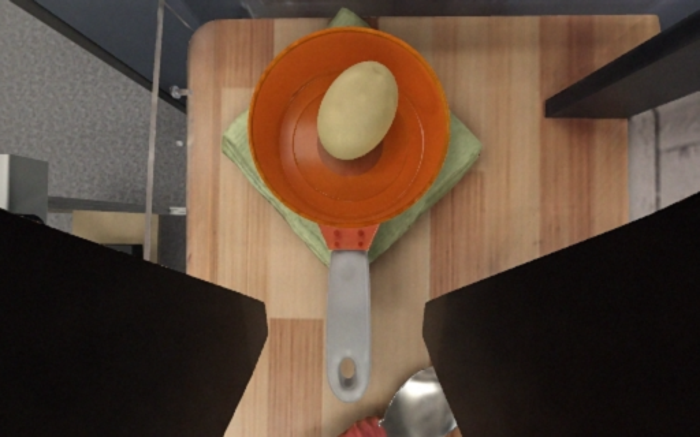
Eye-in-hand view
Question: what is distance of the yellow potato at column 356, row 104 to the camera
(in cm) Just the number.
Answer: 11

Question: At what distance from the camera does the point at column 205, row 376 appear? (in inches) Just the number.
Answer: 2

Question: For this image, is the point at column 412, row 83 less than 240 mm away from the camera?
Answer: yes

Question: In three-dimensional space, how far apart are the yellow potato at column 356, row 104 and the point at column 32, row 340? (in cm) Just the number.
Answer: 11

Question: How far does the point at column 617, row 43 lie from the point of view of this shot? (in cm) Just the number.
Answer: 15

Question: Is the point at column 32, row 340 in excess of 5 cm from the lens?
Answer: no

